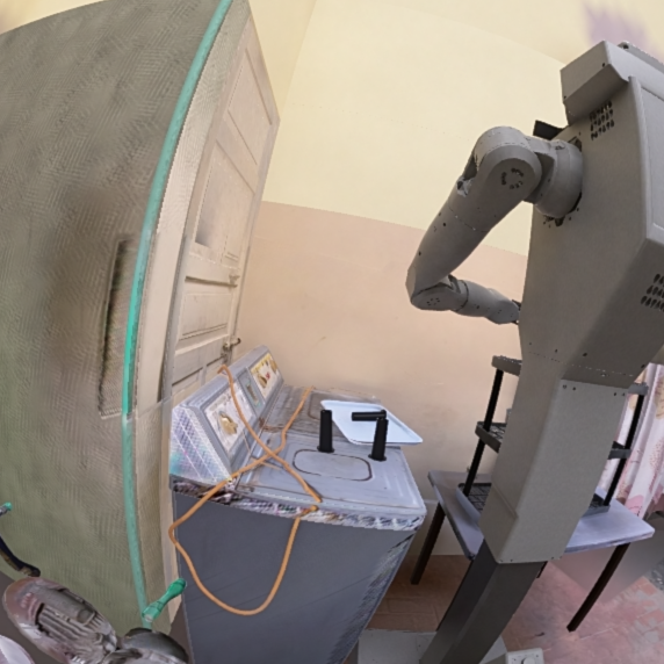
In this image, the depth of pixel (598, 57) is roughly 33.2 cm.
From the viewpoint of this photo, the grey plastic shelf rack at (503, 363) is 107.2 cm away.
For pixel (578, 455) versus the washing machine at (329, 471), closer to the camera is pixel (578, 455).
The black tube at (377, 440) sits 86.2 cm from the camera.
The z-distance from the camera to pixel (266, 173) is 143.4 cm.
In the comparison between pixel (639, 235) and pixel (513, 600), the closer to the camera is pixel (639, 235).
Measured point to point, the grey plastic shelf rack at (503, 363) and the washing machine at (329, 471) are 67.7 cm apart.
